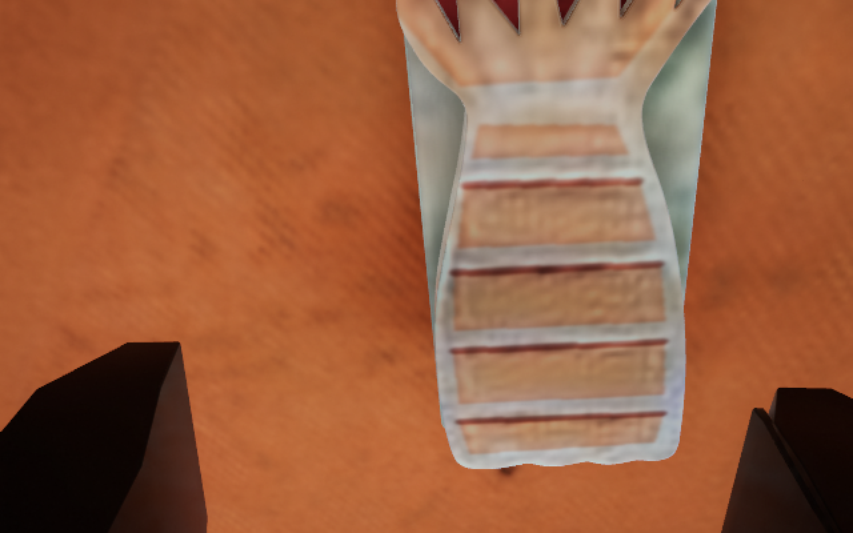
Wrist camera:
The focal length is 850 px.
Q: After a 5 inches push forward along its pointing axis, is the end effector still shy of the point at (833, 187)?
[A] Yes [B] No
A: [B]
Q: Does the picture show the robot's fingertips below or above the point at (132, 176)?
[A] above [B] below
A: [B]
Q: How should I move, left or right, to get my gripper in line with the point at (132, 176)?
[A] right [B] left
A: [B]
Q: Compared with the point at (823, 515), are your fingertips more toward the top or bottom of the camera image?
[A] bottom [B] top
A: [B]
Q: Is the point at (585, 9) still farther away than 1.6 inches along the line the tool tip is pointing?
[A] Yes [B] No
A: [B]
